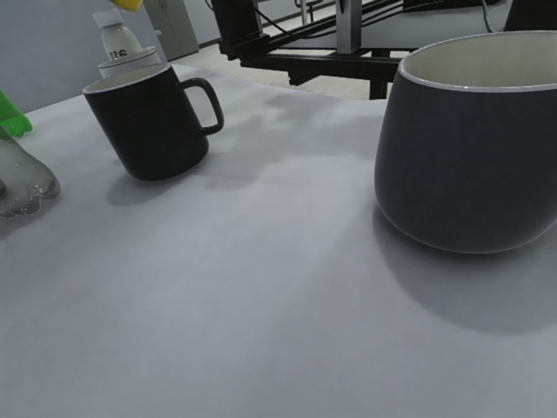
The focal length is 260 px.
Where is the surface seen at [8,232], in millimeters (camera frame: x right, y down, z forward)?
(-261, 22, 247)

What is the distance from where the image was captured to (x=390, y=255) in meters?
0.147

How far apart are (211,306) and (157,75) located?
19.9cm

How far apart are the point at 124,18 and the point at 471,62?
0.965 metres

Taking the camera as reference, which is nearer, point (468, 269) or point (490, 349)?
point (490, 349)

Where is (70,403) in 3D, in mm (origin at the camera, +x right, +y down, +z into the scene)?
(-98, 92, 121)

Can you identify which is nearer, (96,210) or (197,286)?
(197,286)

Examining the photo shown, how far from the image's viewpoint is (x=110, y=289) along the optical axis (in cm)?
16.8

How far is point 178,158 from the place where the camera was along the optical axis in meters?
0.254

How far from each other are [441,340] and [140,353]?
145 millimetres

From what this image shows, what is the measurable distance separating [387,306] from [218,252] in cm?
10.9

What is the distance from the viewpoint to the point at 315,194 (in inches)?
7.91

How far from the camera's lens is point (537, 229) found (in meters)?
0.115

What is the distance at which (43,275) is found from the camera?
0.191 meters

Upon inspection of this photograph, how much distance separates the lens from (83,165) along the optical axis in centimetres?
33.7

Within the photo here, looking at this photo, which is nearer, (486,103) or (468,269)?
(486,103)

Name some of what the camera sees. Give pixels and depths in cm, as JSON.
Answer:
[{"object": "black cup", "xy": [124, 100], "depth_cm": 21.3}, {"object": "white milk bottle", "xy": [117, 36], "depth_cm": 41.3}]

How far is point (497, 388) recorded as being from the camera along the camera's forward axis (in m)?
0.096
